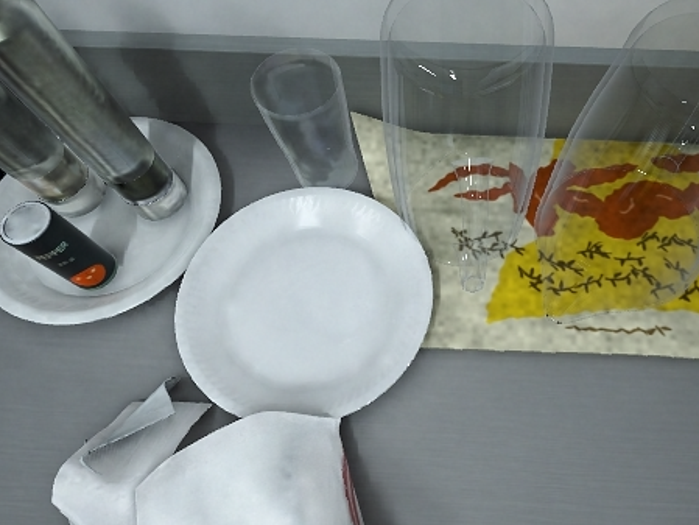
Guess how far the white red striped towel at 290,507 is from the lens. 36.5cm
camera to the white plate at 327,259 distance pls 49.8cm
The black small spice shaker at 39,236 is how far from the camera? 45.1cm
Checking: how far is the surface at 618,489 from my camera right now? 36.7cm
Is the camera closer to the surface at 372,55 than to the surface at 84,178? yes
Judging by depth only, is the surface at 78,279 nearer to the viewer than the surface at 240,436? no
